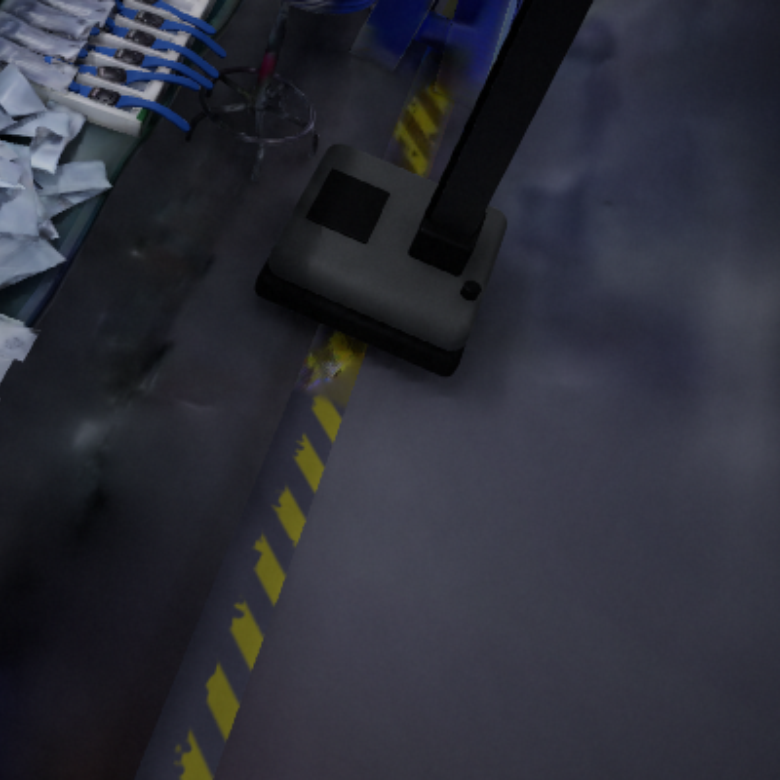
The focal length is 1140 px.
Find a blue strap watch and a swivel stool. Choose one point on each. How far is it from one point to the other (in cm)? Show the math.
Blue strap watch: at (137, 16), depth ≈ 190.0 cm
Swivel stool: at (258, 104), depth ≈ 291.0 cm
Gap across the image ≈ 24.2 cm
Depth gap = 291.0 − 190.0 = 101.0 cm
Straight-line distance = √(gap across the image² + depth gap²) = √(24.2² + 101.0²) = 103.9 cm
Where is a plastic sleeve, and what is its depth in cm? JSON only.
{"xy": [6, 28], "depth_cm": 176.4}
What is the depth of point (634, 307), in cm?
292.0
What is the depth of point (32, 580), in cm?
206.9
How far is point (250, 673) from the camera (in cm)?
204.7
